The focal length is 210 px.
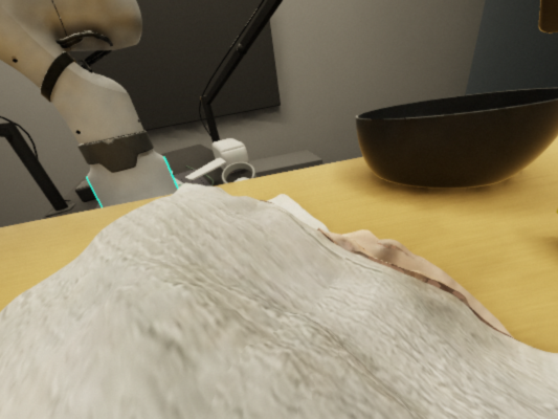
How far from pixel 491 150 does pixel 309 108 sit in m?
1.798

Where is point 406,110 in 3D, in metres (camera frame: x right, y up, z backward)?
(0.175, 0.139, -0.304)

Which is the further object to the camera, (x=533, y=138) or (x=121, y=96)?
(x=121, y=96)

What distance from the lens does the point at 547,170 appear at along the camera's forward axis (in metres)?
0.218

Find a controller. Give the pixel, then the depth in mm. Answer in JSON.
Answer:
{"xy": [235, 166], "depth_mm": 580}

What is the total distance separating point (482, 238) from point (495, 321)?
0.086 m

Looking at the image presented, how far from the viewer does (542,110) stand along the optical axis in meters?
0.154

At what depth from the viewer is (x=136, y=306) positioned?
3.9 centimetres

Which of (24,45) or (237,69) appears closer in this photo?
(24,45)

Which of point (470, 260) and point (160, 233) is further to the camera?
point (470, 260)

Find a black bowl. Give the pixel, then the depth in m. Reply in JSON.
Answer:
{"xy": [501, 127], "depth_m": 0.160}

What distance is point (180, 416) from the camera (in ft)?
0.099

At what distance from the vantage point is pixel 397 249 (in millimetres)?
88

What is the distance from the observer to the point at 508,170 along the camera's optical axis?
18.5 centimetres

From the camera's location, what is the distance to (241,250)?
0.216 ft

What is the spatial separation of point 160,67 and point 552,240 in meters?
1.946

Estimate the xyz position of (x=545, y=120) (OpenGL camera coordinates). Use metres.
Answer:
(0.186, 0.062, -0.159)

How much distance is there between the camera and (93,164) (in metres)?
0.361

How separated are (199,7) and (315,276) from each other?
1935mm
